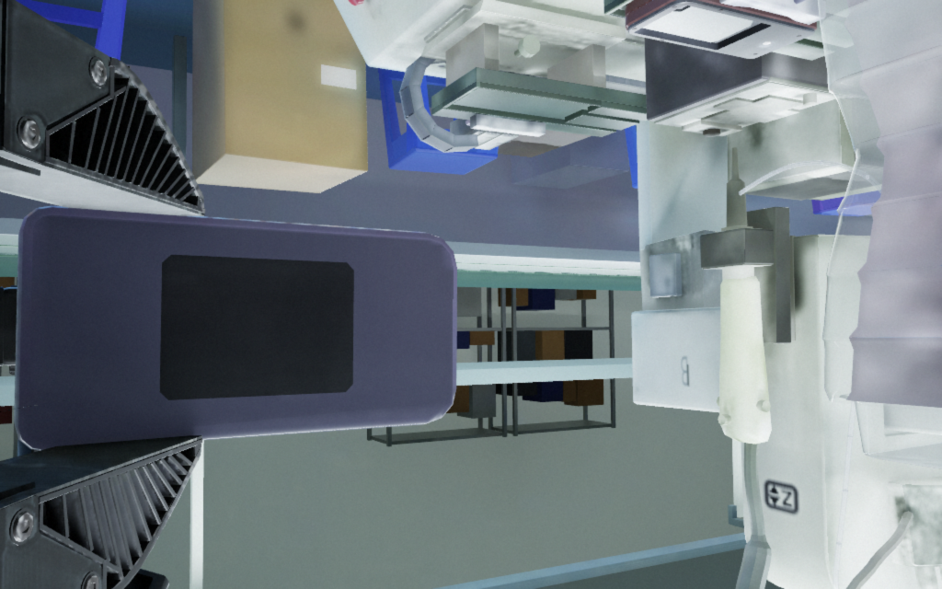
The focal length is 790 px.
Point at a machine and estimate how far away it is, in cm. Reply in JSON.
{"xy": [552, 41], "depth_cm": 67.0}
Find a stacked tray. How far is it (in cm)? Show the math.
Position in the image: (867, 293)
Edge pixels: (882, 269), (882, 339)
Apparent size = 339 - 269 = 70 px
True size ~ 1.9 cm
Depth = focal length * true size / apparent size = 790 * 1.9 / 70 = 21.4 cm
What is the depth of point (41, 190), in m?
0.153
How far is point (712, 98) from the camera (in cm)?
60.7
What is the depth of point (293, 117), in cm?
196.3
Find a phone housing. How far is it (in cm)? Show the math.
Position in the image: (107, 280)
Edge pixels: (16, 327), (457, 338)
Apparent size = sqrt((457 - 16)**2 + (338 - 327)**2) = 441 px
True size ~ 10.8 cm
Depth = focal length * true size / apparent size = 790 * 10.8 / 441 = 19.3 cm
